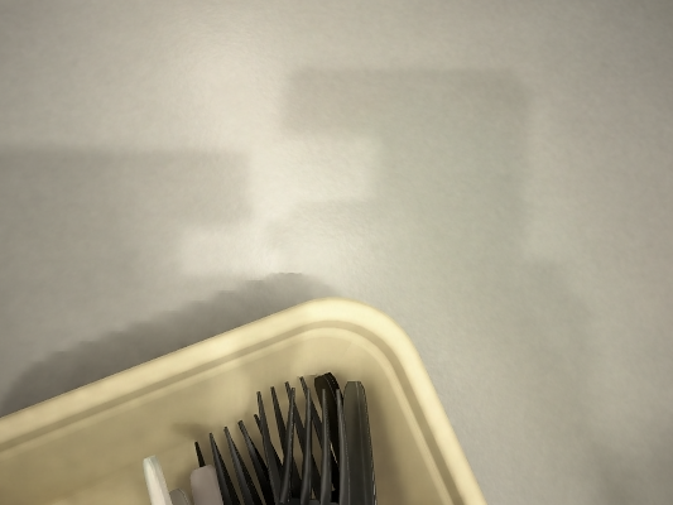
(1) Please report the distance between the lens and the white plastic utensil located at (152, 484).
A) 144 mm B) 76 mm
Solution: A
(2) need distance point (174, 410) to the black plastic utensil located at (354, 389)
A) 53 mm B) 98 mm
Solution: A
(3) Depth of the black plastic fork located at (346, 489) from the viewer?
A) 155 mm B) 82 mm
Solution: A
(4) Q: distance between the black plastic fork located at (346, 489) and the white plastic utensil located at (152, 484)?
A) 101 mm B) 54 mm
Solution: B
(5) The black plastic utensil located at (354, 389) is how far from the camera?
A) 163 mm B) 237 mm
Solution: A
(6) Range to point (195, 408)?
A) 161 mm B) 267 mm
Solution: A
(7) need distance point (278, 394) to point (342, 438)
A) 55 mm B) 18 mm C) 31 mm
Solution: C
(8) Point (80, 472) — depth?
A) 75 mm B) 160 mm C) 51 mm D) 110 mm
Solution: B
